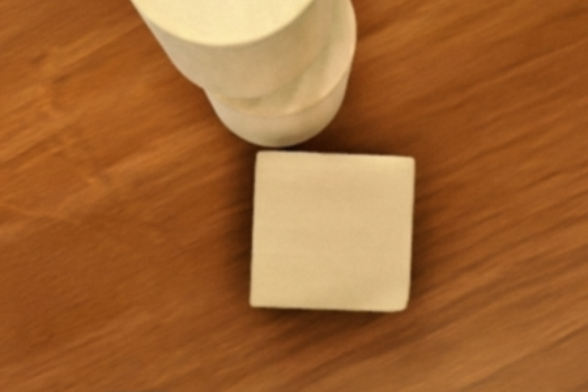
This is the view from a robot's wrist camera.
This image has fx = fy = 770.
Give me the width of the block, please.
A. 0.6 in
B. 0.3 in
C. 1.2 in
D. 2.2 in
=> C.
Quick one: depth of the wooden cylinder at pixel <292, 123>?
A. 11.2 in
B. 5.3 in
C. 23.4 in
D. 2.6 in
=> B.
Please tell me the depth of the block as seen from the camera.
A. 12.1 in
B. 54.7 in
C. 5.7 in
D. 25.7 in
=> C.
